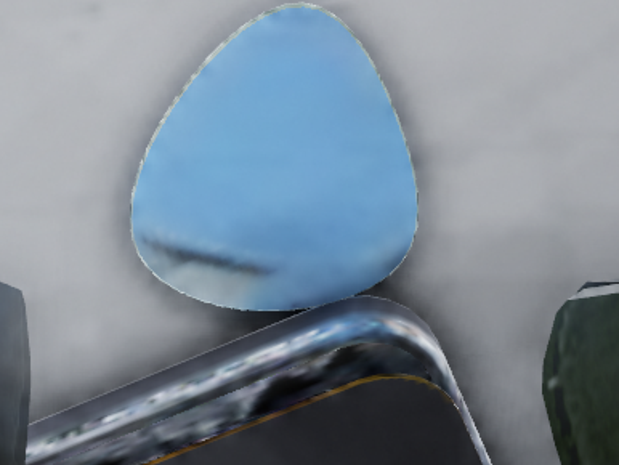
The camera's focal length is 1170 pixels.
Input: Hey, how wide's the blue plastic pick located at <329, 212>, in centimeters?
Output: Roughly 3.0 centimeters
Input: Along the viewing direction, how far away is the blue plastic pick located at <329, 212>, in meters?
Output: Roughly 0.126 meters
